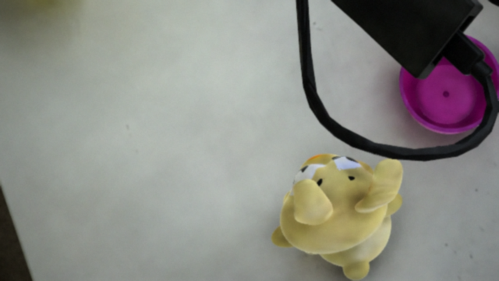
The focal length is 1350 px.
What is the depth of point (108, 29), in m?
0.83
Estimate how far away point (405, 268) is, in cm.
79.0
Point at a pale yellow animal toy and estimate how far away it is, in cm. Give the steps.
Position in the image: (317, 221)
Edges: (319, 255), (362, 161)
Size in the image = √((362 - 319)² + (255 - 161)²) = 103 px
Physical size ≈ 5.6 cm
Distance = focal length · physical size / size in the image = 1350 · 5.6 / 103 = 73.4 cm
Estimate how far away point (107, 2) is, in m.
0.83
